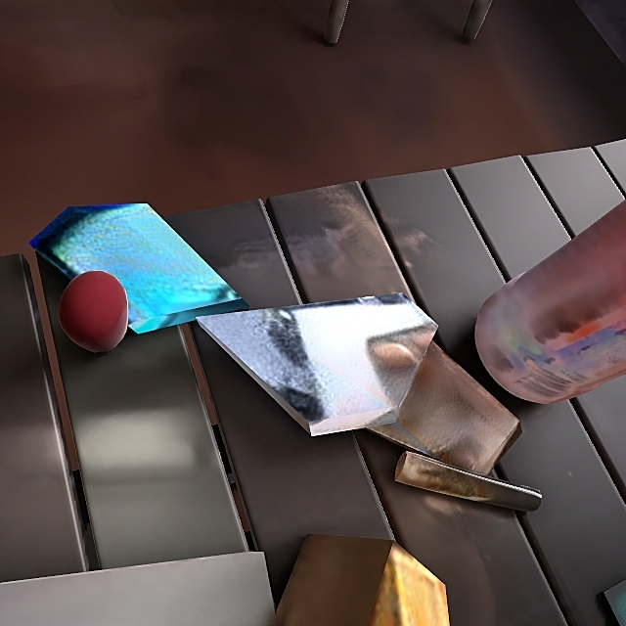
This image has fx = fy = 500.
The physical width of the thin dark brown bar comes out to 0.5 inches.
The physical length of the thin dark brown bar comes to roughly 2.7 inches.
In the comparison between the chair at [334, 22] and the small white packet at [379, 340], the closer to the camera is the small white packet.
